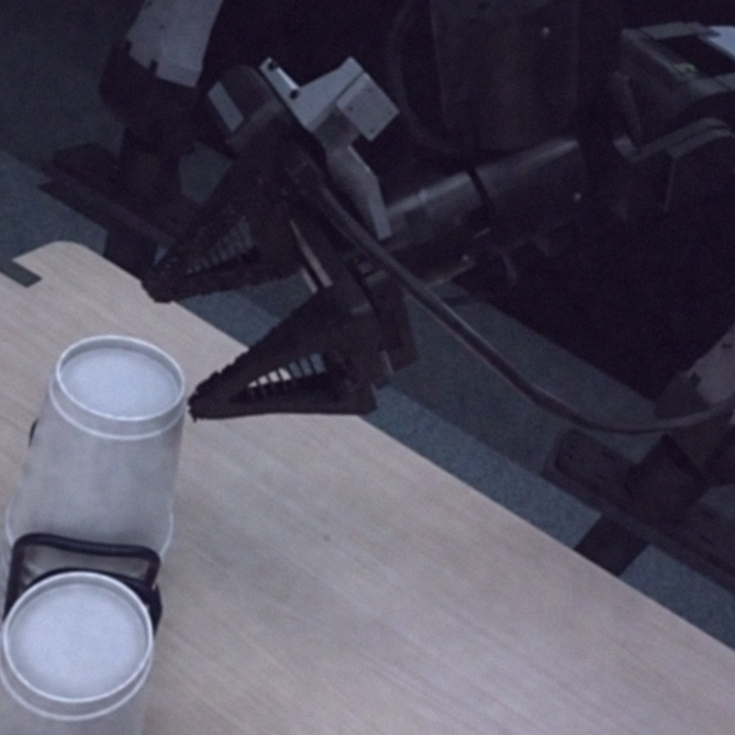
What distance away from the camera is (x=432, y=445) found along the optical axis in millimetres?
1770

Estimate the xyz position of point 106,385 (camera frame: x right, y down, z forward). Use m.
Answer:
(-0.123, 0.008, 0.357)

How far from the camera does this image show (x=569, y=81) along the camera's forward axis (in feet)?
1.035

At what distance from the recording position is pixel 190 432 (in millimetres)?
630

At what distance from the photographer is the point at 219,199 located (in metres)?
0.366

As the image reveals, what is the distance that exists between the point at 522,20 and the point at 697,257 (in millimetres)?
1973

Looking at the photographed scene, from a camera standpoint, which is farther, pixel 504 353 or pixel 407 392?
pixel 504 353

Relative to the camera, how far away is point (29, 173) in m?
2.018

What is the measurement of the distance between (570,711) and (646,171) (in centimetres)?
39.9

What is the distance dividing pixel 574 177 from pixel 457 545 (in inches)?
14.82

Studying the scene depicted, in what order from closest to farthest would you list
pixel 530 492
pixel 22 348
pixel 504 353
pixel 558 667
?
pixel 558 667 → pixel 22 348 → pixel 530 492 → pixel 504 353

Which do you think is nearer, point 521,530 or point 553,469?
point 521,530

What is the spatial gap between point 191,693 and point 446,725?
173 millimetres

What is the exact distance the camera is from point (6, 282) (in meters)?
0.686

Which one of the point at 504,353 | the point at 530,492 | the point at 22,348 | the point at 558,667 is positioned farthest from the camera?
the point at 504,353

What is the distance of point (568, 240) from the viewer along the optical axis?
390 mm

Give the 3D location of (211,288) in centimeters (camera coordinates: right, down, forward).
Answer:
(-8.0, -4.0, 39.2)

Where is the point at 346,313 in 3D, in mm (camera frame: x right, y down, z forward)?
(-8, -21, 299)

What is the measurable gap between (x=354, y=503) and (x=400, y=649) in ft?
0.434

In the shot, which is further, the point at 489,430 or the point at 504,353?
the point at 504,353

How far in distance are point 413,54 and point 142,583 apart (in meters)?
2.042

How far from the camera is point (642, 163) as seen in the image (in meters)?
0.343

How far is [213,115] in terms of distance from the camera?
0.976ft
